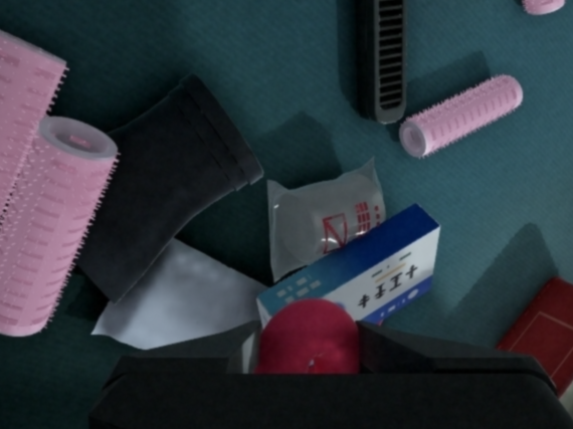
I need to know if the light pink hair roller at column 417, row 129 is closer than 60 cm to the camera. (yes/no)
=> yes
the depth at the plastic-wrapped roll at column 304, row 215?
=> 28.7 cm
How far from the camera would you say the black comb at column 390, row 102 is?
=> 31.6 cm
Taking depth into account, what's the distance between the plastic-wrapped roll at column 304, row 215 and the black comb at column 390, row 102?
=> 7.7 cm
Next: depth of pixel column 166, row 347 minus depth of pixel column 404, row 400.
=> 2.2 cm
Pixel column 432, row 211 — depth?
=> 38.1 cm
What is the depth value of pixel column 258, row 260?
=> 31.9 cm
